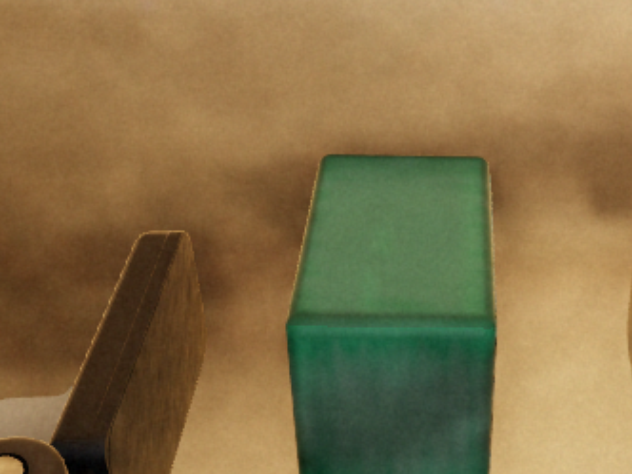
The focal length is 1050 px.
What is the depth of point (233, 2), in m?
0.145
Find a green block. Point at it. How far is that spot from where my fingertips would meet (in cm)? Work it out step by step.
Where the fingertips would meet: at (416, 256), depth ≈ 14.8 cm
Green block: at (377, 313), depth ≈ 12.7 cm
Forward = object depth - fingertip depth = 12.7 - 14.8 = -2.1 cm
Right of the fingertips ≈ -0.4 cm
Down from the fingertips ≈ 0.4 cm
Total distance = sqrt(forward^2 + right^2 + down^2) = sqrt((-2.1)^2 + (-0.4)^2 + 0.4^2) = 2.2 cm
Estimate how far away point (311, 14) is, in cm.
14.6
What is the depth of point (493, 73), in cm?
15.2
